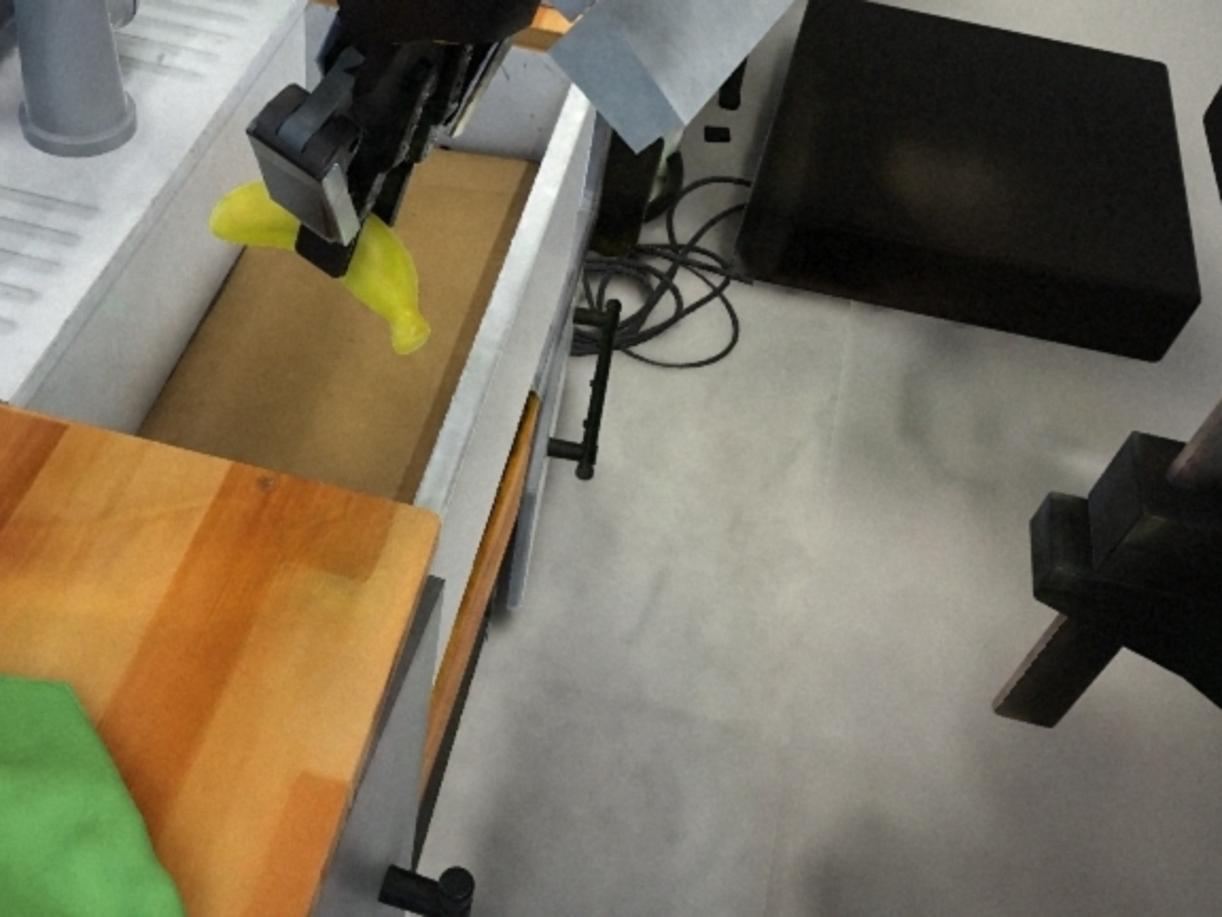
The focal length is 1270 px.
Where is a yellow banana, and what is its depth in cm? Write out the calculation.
Position in the image: (385, 285)
Edges: (364, 303), (413, 264)
Size in pixels = √((413 − 364)² + (303 − 264)²) = 63 px
True size ≈ 2.4 cm
Distance = focal length × true size ÷ size in pixels = 1270 × 2.4 ÷ 63 = 48.4 cm
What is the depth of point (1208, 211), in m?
1.60
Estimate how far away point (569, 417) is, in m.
1.26
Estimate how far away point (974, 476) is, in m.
1.26
